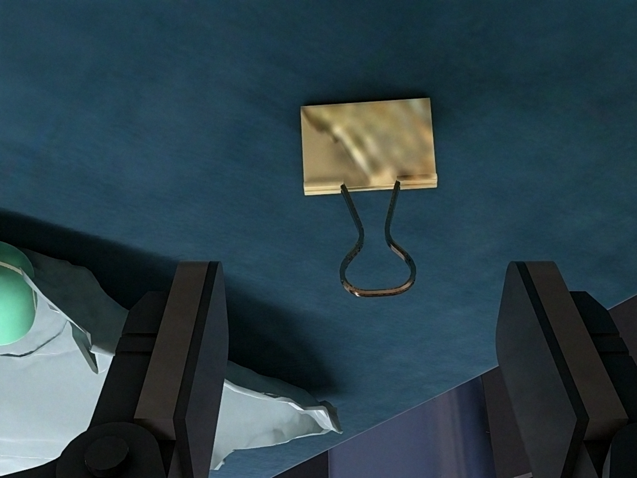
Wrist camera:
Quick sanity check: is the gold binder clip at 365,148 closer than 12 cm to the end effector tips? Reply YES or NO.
YES
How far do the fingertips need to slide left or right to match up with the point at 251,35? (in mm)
Left by 23 mm
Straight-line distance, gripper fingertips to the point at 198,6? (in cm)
7.8 cm
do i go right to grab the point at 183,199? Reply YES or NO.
NO
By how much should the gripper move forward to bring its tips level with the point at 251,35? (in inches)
2.6 in
